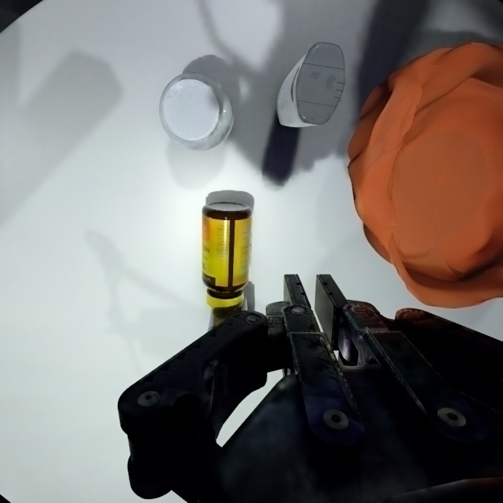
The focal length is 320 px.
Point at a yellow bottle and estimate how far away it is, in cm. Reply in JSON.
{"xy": [217, 232], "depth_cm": 30.5}
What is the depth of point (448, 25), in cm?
29.6
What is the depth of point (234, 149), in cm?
32.6
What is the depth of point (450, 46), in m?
0.30
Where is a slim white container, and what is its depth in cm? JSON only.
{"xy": [286, 111], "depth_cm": 25.4}
